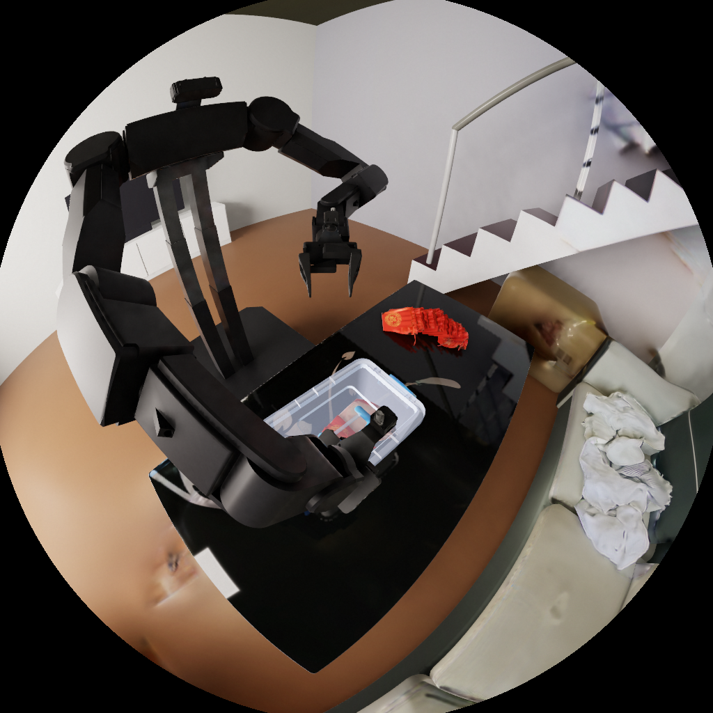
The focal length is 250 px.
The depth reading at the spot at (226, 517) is 42 cm.
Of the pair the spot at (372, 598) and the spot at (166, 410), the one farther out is the spot at (372, 598).
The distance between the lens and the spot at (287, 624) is 27 cm.
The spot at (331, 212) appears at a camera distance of 37 cm.
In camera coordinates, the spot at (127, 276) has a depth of 19 cm.
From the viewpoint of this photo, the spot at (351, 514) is 45 cm away.
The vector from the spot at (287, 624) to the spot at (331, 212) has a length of 76 cm.
